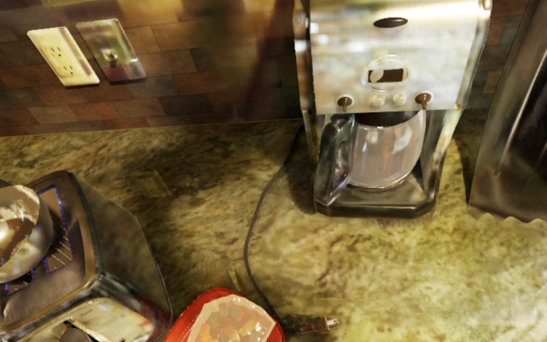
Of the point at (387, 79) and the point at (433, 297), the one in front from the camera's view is the point at (387, 79).
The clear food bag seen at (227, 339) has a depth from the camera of 51.5 cm.
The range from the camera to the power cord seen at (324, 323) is 51.3 cm.
